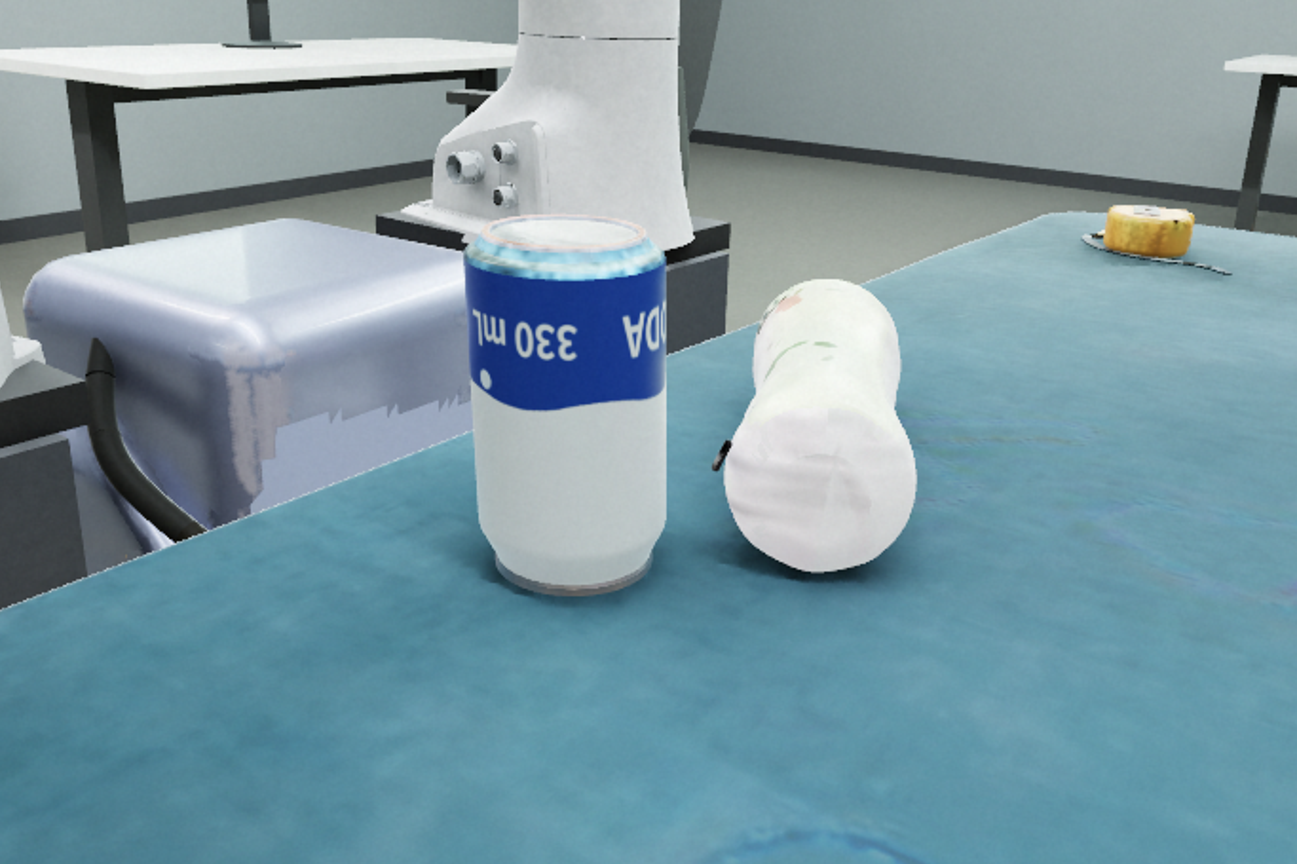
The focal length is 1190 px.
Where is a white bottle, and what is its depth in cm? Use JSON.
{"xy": [836, 506], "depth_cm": 38.9}
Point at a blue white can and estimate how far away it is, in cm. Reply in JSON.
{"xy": [606, 354], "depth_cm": 35.7}
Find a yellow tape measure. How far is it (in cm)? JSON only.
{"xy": [1161, 230], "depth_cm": 89.8}
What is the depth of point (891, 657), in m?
0.358
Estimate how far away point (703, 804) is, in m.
0.292
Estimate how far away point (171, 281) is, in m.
0.631
